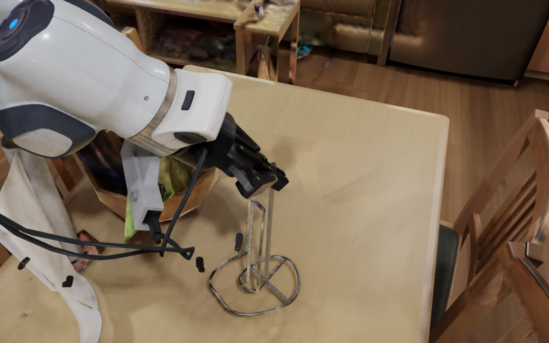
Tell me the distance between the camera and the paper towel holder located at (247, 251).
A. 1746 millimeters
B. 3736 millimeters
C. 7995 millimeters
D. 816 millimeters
D
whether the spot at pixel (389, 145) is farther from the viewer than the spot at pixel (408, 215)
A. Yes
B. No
A
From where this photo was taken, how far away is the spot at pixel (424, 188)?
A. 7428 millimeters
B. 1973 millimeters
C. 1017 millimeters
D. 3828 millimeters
C
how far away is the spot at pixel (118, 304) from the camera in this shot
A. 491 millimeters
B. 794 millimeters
B
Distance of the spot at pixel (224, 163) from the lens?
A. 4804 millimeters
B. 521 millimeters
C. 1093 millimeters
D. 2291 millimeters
B
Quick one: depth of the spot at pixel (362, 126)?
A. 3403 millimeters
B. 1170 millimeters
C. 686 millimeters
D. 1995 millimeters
B
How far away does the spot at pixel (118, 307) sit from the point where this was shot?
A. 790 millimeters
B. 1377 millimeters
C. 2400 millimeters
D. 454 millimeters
A
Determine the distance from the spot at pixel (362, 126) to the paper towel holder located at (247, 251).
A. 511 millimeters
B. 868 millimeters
A
